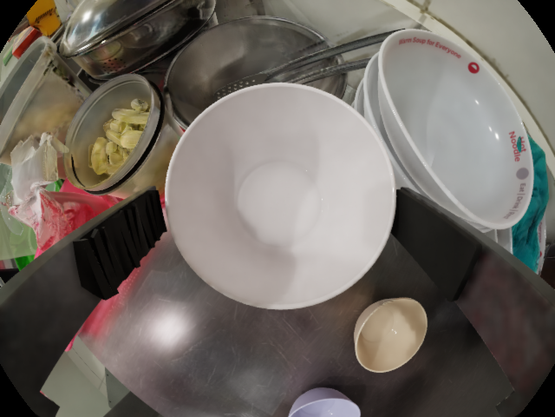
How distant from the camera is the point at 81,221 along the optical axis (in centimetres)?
15.8

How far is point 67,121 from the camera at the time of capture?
161 mm

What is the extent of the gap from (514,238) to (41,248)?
1.573ft

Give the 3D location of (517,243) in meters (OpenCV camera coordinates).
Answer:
(0.256, 0.037, 0.129)

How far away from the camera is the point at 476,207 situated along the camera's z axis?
0.126 m

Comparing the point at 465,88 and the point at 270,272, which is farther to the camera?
the point at 465,88

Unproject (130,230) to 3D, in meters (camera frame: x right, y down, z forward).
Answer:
(-0.049, 0.007, 0.061)

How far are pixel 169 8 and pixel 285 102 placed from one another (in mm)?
191

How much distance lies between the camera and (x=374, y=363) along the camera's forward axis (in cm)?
19.1

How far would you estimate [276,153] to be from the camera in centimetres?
12.3

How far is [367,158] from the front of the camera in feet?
0.300

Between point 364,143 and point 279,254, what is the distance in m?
0.070

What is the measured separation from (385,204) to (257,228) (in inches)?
2.67

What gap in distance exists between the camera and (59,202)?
13.5cm

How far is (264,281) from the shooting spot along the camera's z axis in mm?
91

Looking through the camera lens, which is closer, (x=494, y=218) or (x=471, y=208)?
(x=494, y=218)

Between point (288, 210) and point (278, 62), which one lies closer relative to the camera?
point (288, 210)
